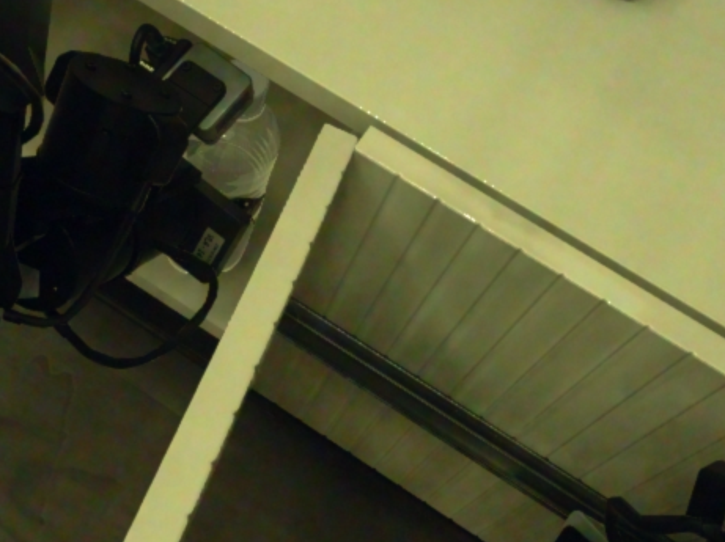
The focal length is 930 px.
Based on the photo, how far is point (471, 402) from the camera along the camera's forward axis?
21.04 inches

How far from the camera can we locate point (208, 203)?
0.533 m

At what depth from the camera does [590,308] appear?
427 mm

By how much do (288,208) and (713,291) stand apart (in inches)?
7.76

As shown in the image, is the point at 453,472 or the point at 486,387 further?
the point at 453,472

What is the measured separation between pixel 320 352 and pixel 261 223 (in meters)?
0.204

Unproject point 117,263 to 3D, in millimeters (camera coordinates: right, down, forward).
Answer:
(-126, -4, 467)

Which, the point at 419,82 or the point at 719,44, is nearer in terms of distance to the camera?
the point at 419,82

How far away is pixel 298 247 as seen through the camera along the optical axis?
1.282 feet

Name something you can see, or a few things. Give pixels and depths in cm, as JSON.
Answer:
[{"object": "cabinet door", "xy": [170, 522], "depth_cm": 32.2}]

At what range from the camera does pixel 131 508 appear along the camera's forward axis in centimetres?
74.3

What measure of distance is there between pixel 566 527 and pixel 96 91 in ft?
1.030

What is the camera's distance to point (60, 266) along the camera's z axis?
436 millimetres

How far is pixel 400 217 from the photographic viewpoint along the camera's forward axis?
0.445 m

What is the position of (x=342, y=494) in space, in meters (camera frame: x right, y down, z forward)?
(-0.018, 0.190, 0.798)

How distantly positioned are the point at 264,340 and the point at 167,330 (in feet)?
1.144

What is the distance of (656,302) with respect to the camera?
1.399 ft

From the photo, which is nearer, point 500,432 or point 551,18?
point 551,18
